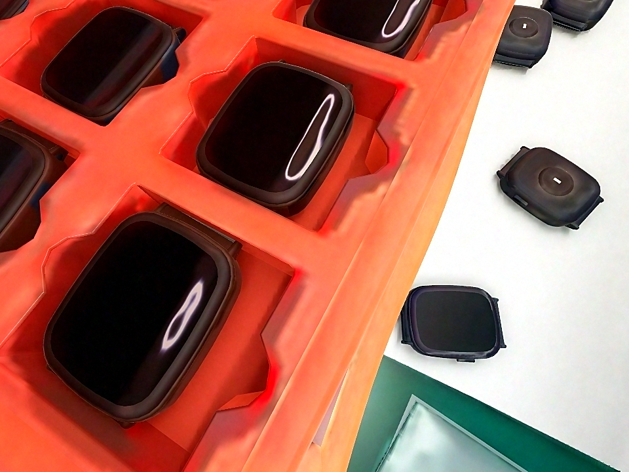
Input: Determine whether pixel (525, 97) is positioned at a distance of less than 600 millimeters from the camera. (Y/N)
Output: Y
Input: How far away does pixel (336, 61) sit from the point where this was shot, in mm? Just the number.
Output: 101
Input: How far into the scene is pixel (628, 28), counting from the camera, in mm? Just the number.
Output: 272
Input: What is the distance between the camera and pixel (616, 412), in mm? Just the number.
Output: 192
